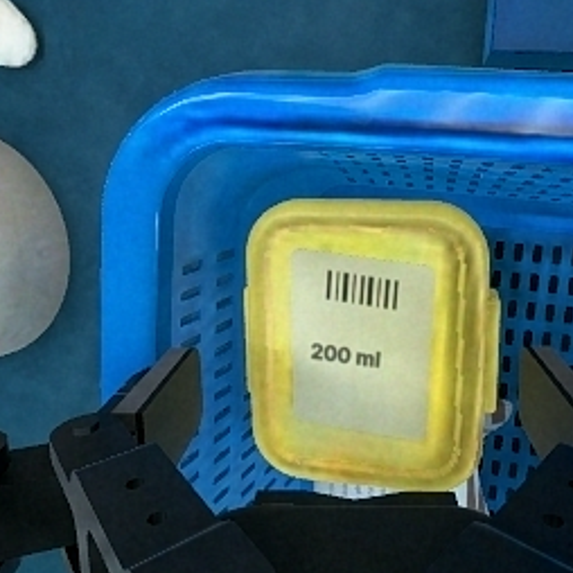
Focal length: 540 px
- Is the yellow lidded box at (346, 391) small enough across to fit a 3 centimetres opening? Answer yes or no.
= No.
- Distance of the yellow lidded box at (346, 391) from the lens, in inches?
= 6.5
